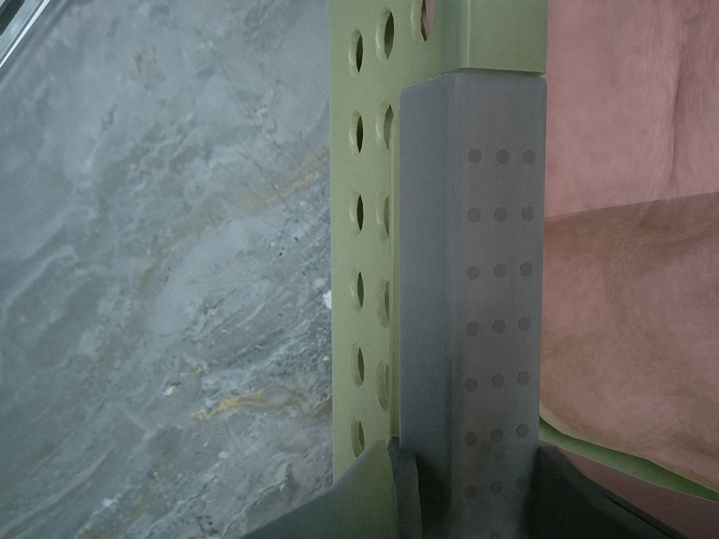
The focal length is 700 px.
**What is the depth value of the surface at (251, 527), in inches?**
Around 11.6 inches

**Along the optical axis, what's the offset from the surface at (430, 490) to the surface at (368, 381), in inches?**
Around 2.0 inches

**Compute the depth of the surface at (33, 453) in camera coordinates. In inches, please.**
Around 10.4 inches

**how much behind the surface at (46, 67) is the surface at (227, 495)
In inches, please.**
Around 1.5 inches

**In this picture, how far from the camera is the surface at (215, 365), in inches?**
Around 11.1 inches

